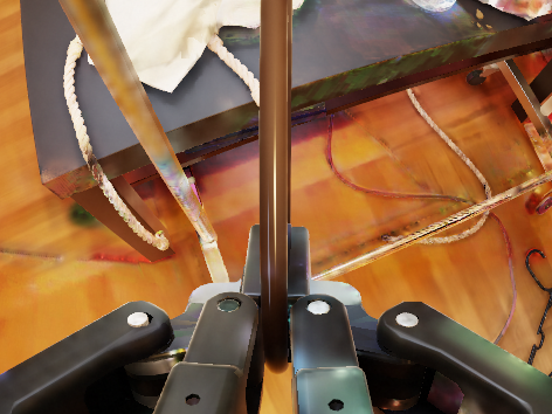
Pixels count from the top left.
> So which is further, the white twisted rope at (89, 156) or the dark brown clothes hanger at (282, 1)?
the white twisted rope
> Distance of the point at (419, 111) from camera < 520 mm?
no
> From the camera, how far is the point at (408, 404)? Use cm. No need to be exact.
9 cm
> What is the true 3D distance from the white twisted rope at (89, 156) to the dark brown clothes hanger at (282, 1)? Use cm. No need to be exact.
37 cm
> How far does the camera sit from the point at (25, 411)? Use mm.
67 mm
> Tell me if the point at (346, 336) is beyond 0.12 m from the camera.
no
